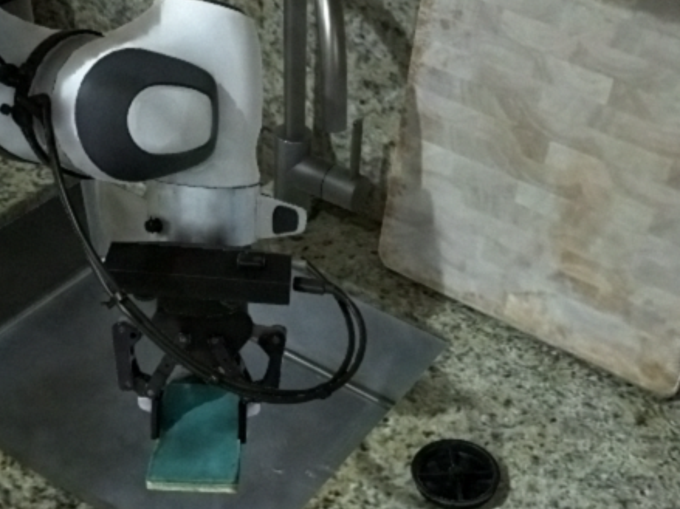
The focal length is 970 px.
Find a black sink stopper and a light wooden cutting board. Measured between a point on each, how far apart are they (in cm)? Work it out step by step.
Black sink stopper: pixel (448, 464), depth: about 91.9 cm
Light wooden cutting board: pixel (603, 144), depth: about 91.5 cm
Gap across the image: about 33.5 cm
Depth gap = 91.9 - 91.5 = 0.4 cm
Total distance = sqrt(gap across the image^2 + depth gap^2) = sqrt(33.5^2 + 0.4^2) = 33.5 cm
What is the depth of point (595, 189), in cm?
94.2
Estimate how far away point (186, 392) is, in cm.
87.6
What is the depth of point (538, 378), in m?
1.029
